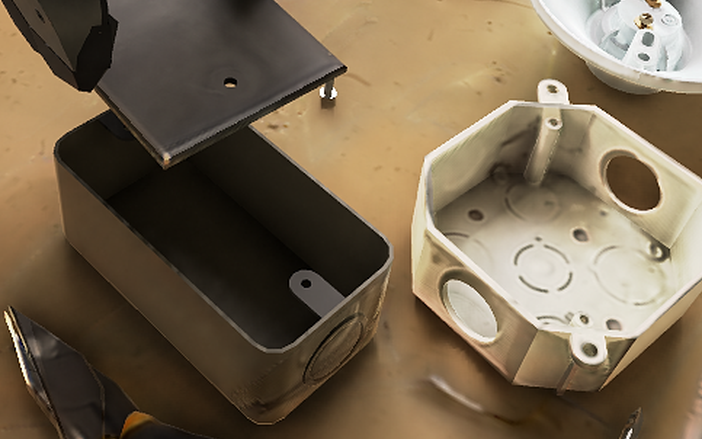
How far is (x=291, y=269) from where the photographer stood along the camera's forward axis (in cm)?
37.2

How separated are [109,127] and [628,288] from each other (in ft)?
0.606

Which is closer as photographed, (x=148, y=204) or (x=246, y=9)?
(x=246, y=9)

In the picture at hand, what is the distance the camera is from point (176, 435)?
1.041 ft

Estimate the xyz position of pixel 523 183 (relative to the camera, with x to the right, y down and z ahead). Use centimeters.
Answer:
(6.4, -1.3, 41.0)

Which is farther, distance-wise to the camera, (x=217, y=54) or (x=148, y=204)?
(x=148, y=204)

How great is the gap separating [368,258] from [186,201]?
7.7 cm

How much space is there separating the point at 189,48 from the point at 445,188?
11.2cm

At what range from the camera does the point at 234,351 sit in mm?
314

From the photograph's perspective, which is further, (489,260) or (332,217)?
(489,260)

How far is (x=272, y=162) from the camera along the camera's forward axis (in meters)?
0.355

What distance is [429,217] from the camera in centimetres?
35.0

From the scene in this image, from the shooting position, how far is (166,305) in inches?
13.11

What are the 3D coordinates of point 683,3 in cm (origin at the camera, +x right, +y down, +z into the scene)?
(13.8, -9.0, 46.1)

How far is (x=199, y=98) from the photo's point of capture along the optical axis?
31.1cm

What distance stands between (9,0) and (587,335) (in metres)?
0.193

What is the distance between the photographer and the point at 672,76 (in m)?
0.415
